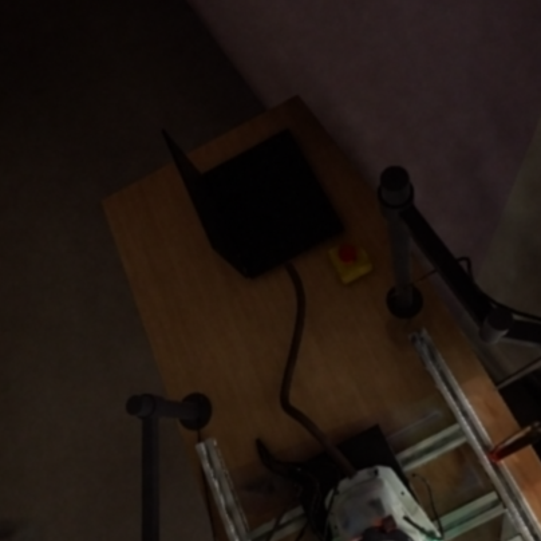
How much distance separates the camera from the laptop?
Approximately 122.4 cm
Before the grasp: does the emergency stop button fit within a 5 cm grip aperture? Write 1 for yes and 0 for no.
0
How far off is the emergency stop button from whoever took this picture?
Approximately 110.4 cm
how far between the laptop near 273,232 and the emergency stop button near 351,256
Approximately 20.7 cm
